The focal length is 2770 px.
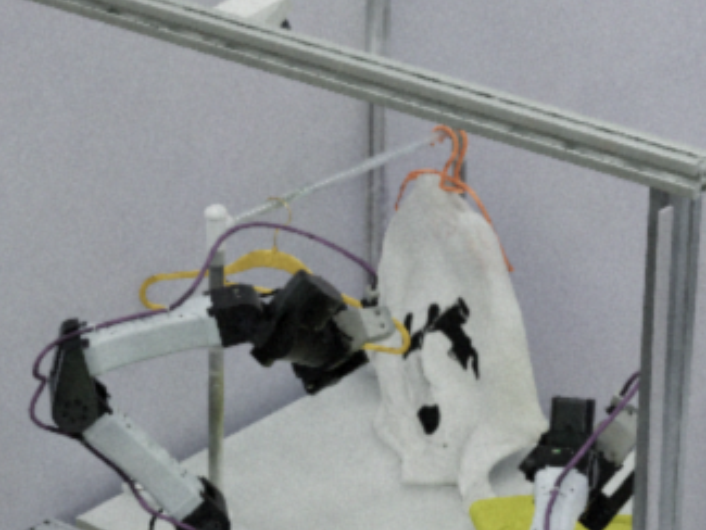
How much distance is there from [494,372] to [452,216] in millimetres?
255

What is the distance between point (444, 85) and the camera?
293.7 centimetres

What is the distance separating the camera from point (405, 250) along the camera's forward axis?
14.314ft

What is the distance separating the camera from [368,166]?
160.95 inches

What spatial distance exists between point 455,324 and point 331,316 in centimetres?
51.3

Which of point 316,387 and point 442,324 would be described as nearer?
point 316,387

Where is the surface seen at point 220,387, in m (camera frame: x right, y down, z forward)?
(-0.189, 0.176, 3.970)

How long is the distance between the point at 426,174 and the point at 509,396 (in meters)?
0.374

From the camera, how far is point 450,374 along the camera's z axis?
4.302m

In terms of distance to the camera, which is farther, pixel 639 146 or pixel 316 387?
pixel 316 387

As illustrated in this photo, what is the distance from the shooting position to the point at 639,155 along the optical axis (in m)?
2.784

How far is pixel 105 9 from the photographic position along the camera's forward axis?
3.230 m

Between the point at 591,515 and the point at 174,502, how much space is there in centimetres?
58.5

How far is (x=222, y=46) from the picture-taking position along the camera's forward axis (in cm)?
311.6

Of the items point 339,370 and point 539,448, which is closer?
point 539,448

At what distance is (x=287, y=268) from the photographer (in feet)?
13.131

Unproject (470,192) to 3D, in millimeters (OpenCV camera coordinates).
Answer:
(178, -111, 4205)
